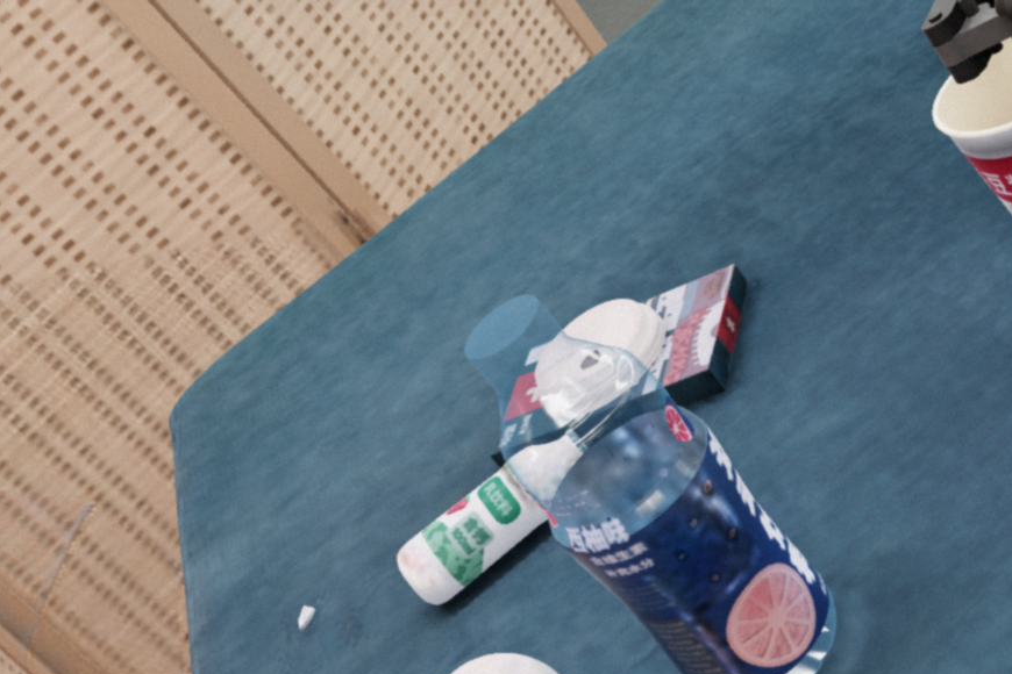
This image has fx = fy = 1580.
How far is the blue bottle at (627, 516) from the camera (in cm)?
59.8
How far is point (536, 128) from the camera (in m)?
1.306
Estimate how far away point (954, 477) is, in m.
0.671
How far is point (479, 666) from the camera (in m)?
0.672
